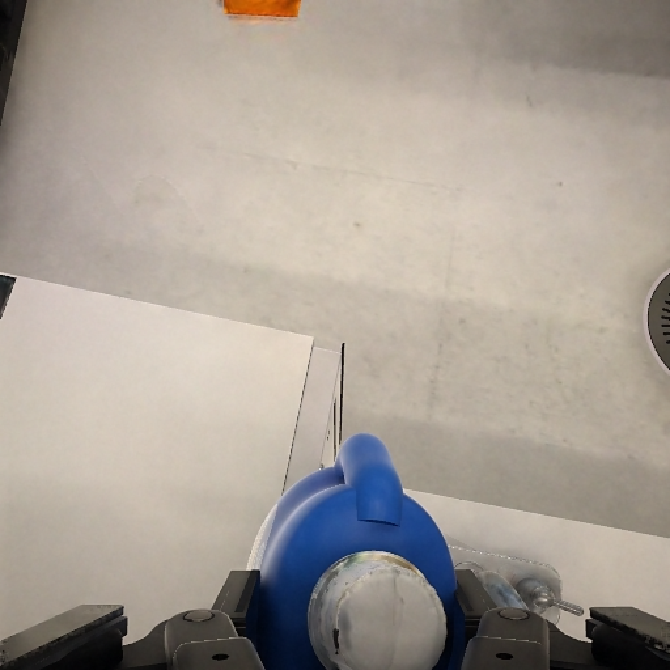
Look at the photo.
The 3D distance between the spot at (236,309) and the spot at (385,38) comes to 57.2 cm.
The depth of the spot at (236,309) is 116.3 cm.
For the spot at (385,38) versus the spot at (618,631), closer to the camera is the spot at (618,631).
